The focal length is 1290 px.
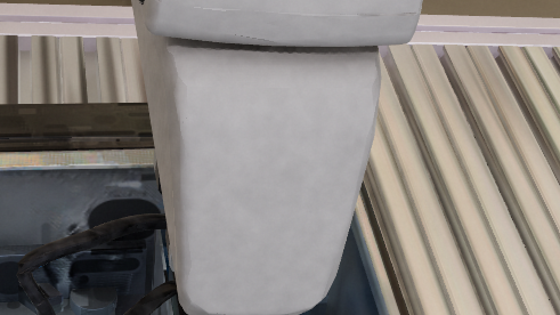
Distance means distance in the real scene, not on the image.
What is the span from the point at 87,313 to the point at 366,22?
0.246 metres

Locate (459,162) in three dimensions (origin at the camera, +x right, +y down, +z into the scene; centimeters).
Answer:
(11.0, 0.3, 79.3)

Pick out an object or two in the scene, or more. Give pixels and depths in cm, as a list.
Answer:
- black cable (118, 227): 41.6 cm

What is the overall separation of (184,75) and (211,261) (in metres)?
0.047

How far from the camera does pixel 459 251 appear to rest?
74.4cm

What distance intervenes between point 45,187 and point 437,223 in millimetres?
316

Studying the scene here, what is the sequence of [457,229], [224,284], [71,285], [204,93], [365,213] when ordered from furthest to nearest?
[457,229]
[71,285]
[365,213]
[224,284]
[204,93]

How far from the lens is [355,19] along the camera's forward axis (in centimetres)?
29.2

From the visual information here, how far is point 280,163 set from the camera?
0.303 metres

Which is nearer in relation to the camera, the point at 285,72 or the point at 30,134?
the point at 285,72

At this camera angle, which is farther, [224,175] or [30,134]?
[30,134]

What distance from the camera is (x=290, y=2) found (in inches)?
11.24

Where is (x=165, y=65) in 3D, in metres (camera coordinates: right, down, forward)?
(-0.026, -0.021, 0.301)

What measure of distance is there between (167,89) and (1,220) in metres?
0.207

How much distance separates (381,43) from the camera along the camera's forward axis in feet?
0.985

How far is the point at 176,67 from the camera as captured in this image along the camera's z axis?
0.296 meters

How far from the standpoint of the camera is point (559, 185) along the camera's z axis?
78.4cm

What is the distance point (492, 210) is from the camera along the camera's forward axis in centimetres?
75.8
